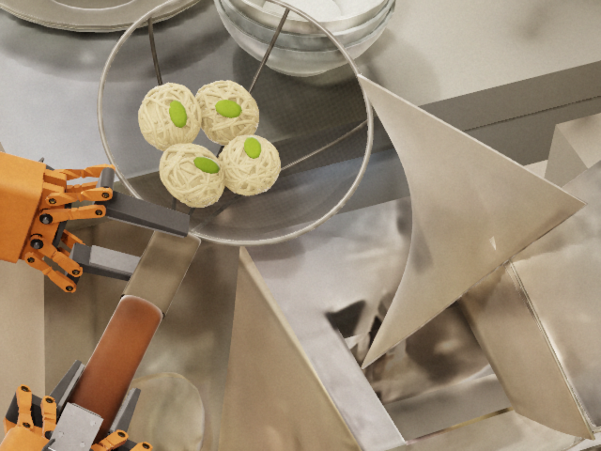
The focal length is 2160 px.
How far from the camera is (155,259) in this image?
1.691 metres

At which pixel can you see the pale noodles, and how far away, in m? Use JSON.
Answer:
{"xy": [207, 93], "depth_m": 1.810}

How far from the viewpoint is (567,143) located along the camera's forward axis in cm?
167.5

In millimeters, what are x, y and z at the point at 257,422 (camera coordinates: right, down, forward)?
(-38, 175, 1914)

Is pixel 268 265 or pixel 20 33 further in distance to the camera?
pixel 20 33

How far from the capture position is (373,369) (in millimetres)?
1816

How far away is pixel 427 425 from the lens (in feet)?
6.069

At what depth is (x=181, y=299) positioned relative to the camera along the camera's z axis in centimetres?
204.7

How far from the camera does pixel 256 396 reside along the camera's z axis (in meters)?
1.900

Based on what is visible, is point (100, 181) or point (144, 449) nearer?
point (144, 449)

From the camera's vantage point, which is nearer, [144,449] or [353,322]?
[144,449]

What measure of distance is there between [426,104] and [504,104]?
90 millimetres

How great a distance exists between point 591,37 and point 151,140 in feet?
1.655

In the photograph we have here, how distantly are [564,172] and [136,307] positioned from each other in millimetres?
351

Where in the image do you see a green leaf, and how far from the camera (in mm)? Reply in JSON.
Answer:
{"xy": [223, 106], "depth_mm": 1804}

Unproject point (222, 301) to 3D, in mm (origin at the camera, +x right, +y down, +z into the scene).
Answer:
(-75, 73, 2075)

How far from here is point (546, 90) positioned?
204.6cm

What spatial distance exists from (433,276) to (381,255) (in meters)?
0.204

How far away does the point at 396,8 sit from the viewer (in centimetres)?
207.7
